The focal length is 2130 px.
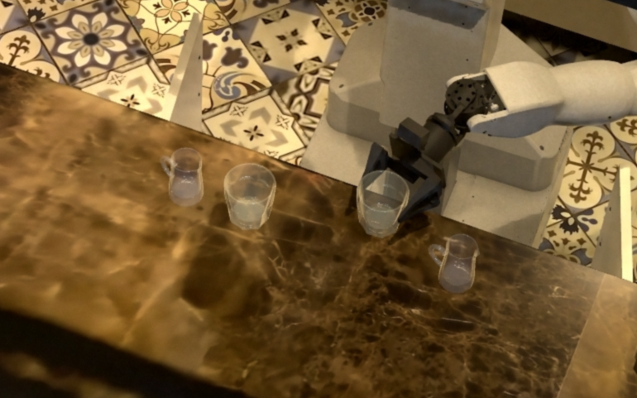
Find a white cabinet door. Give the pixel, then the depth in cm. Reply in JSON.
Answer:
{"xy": [615, 232], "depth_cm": 371.0}

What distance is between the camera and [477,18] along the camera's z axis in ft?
12.245

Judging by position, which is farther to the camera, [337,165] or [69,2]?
[69,2]

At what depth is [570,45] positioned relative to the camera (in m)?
4.899

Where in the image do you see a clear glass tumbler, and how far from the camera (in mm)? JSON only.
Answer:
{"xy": [377, 208], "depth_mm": 3301}

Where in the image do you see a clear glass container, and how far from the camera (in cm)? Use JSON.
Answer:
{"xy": [466, 253], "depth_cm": 325.1}

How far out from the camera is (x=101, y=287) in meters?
3.233

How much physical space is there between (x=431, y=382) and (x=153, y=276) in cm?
45.5

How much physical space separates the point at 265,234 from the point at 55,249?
12.76 inches

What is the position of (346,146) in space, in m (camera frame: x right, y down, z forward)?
(0.057, -0.107, 4.358)

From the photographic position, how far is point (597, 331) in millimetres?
3232

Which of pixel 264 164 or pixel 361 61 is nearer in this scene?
pixel 264 164

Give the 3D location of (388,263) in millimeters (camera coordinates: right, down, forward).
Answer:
(108, 100, 3289)

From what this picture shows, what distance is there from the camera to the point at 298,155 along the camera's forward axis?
15.293 ft

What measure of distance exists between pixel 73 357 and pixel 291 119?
164.8cm

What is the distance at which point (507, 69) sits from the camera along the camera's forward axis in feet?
10.980

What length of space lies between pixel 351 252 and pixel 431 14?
63.9 cm

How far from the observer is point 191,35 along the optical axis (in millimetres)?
3858

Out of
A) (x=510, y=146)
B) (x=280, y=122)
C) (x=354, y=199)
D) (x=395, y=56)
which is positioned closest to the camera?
(x=354, y=199)

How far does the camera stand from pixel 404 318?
3.228 metres
